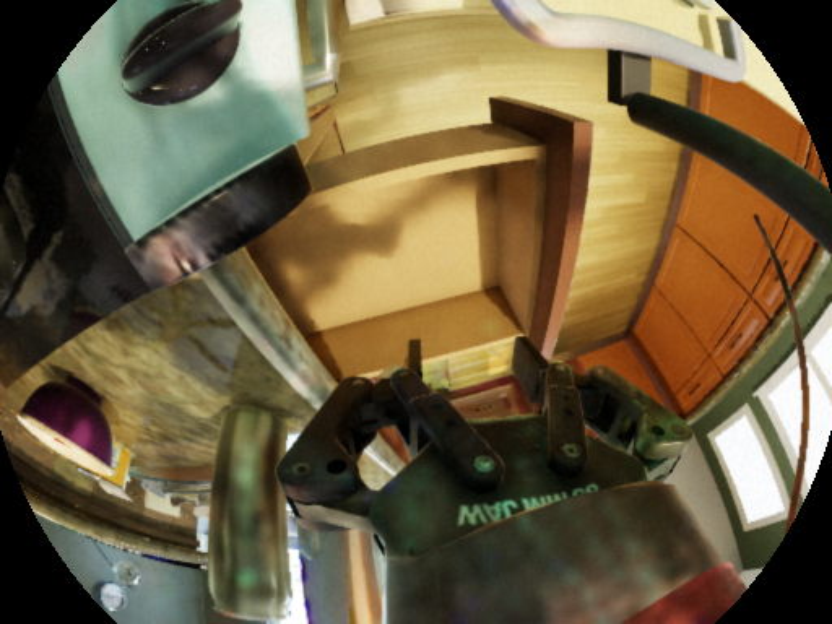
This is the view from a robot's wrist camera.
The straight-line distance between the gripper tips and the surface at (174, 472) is 16.5 inches.
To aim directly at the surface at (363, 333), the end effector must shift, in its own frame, down.
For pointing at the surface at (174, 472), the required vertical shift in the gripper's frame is down.
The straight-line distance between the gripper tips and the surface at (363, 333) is 9.4 inches.
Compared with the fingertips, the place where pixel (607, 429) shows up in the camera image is lower.
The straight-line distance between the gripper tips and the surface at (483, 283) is 9.5 inches.
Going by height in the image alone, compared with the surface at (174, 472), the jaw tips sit higher.
